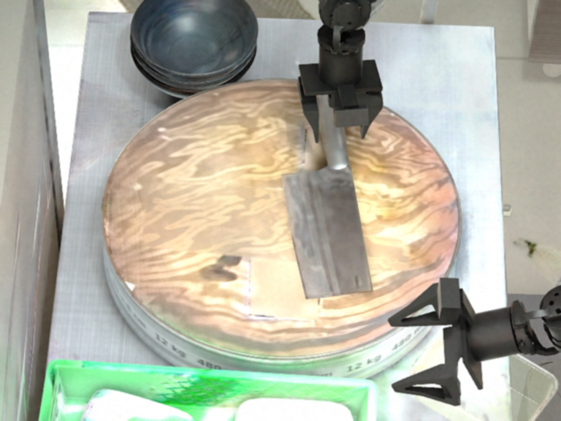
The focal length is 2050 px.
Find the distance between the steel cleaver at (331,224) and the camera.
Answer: The distance from the camera to the steel cleaver at (331,224) is 2.70 metres.
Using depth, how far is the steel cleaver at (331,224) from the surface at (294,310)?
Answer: The estimated distance from the surface at (294,310) to the steel cleaver at (331,224) is 0.14 metres.
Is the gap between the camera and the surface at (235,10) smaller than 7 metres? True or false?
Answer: true
